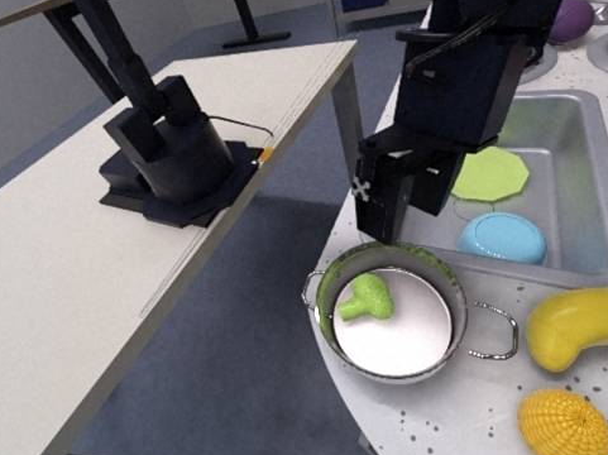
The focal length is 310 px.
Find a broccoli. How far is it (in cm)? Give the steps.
Position in the image: (368, 296)
Edge pixels: (364, 274), (366, 314)
Size in the image = √((366 − 364)² + (314 − 274)²) = 40 px
Real size ≈ 2.9 cm
Distance = focal length × real size / size in the image = 310 × 2.9 / 40 = 22.5 cm
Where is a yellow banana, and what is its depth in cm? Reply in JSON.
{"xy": [599, 311], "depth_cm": 17.1}
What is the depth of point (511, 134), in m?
0.387
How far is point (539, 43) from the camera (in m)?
0.125
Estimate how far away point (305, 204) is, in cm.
107.9
